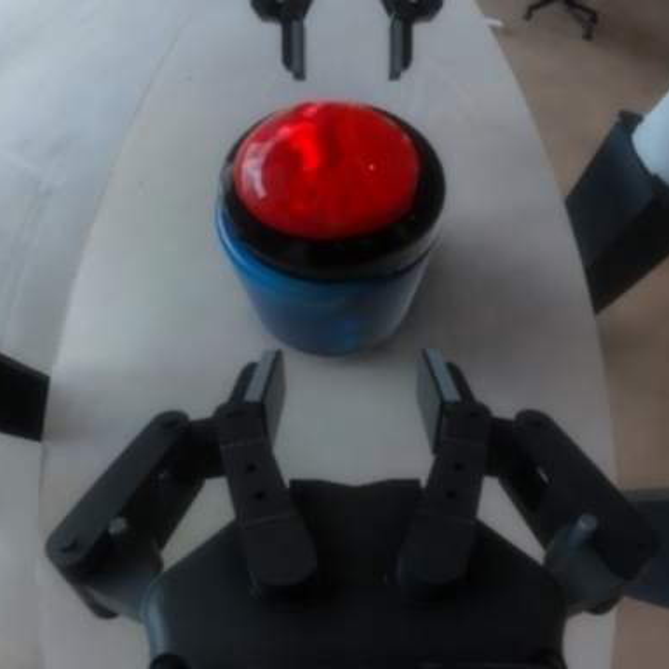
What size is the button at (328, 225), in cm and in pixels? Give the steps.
True span ≈ 9.7 cm
Opposite edges: (219, 182), (426, 264)
Apparent span = sqrt((426 - 219)^2 + (264 - 182)^2) = 223 px
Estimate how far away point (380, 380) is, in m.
0.243
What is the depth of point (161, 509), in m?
0.095
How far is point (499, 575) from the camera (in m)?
0.067
